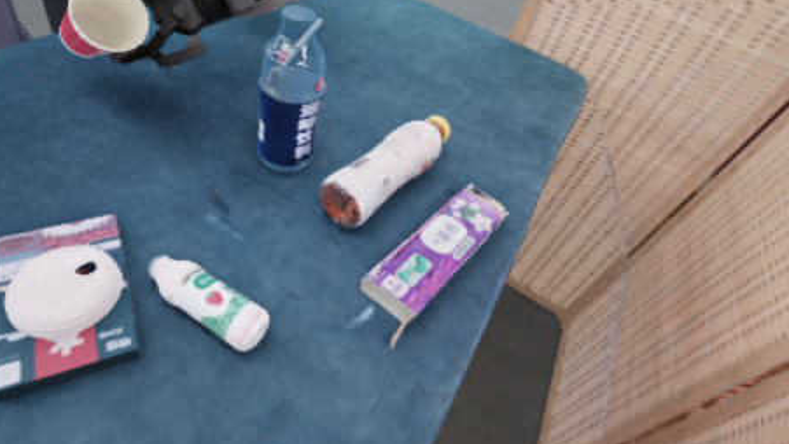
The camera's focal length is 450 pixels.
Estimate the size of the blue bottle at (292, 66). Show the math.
Physical size ≈ 19.2 cm
Endpoints: (289, 171), (294, 5)
Size in the image = √((294 - 289)² + (171 - 5)²) = 166 px
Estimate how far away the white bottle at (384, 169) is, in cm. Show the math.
Physical size ≈ 5.5 cm
Endpoints: (371, 150), (397, 188)
Size in the image = √((397 - 371)² + (188 - 150)²) = 46 px
Depth = focal length × physical size / size in the image = 450 × 5.5 / 46 = 53.8 cm
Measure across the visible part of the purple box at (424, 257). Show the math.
Physical size ≈ 5.9 cm
Endpoints: (405, 241), (448, 279)
Size in the image = √((448 - 405)² + (279 - 241)²) = 57 px
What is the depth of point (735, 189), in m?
0.841
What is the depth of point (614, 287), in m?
1.132
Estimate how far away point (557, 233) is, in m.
1.205
